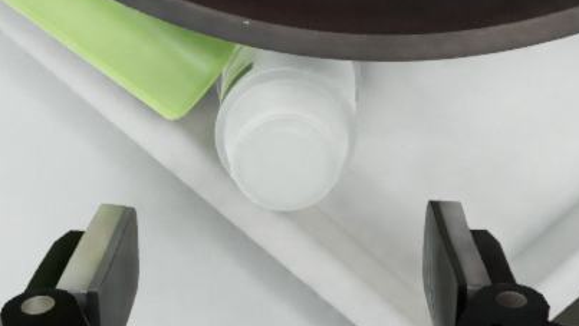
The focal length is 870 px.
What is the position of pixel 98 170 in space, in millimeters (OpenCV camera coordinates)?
(-66, 2, 303)

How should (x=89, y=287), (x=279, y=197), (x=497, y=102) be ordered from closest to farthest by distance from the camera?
(x=89, y=287)
(x=279, y=197)
(x=497, y=102)

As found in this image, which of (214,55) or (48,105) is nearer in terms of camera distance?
(214,55)

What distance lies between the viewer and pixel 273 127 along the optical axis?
0.213 m

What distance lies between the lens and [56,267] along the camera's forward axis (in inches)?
6.50

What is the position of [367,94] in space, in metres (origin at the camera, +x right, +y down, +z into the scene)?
(0.025, -0.022, 0.285)

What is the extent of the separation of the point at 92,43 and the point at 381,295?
0.409 feet

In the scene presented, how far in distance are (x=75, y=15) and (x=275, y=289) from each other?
0.133 metres

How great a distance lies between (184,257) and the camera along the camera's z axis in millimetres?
316

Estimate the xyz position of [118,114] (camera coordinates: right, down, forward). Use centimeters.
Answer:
(-5.1, -1.5, 26.3)

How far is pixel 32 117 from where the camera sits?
0.968 feet

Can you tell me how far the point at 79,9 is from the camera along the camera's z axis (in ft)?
0.756

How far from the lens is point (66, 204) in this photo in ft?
1.010

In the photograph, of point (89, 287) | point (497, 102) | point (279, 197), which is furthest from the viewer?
point (497, 102)

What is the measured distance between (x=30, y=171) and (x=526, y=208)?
0.171 m

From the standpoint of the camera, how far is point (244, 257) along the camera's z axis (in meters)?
0.315

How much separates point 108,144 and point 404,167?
3.97 inches

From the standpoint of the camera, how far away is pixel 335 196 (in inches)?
11.78

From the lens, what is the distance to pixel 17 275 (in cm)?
31.9

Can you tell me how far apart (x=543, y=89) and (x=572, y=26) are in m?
0.068

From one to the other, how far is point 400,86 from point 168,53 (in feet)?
0.277

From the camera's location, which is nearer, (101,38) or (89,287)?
(89,287)
